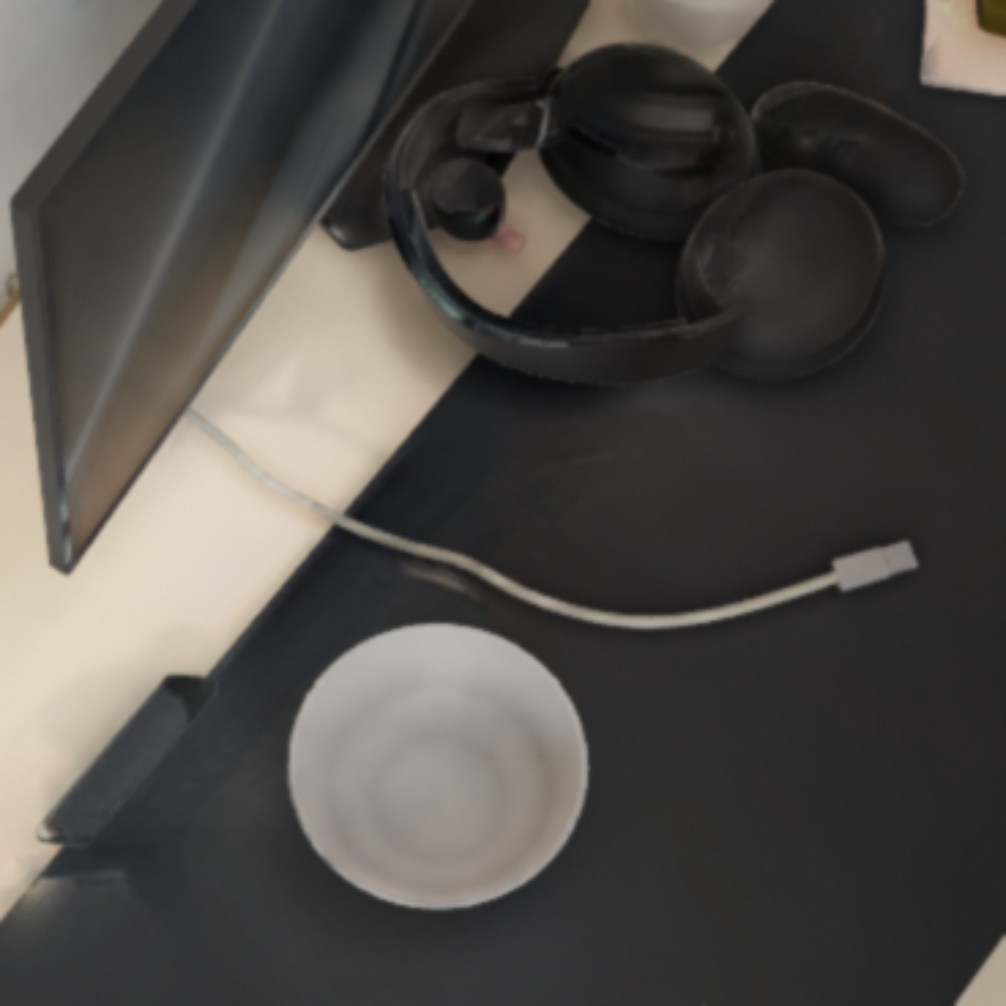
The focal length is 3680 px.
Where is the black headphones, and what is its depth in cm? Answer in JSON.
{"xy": [818, 250], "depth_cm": 164.5}
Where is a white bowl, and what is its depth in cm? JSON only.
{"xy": [433, 755], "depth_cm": 157.9}
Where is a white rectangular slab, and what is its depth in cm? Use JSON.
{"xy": [966, 45], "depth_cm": 173.6}
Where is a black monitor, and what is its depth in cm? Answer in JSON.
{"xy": [291, 28], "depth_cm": 146.7}
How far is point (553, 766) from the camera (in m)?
1.555
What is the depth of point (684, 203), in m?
1.673
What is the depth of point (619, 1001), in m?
1.534
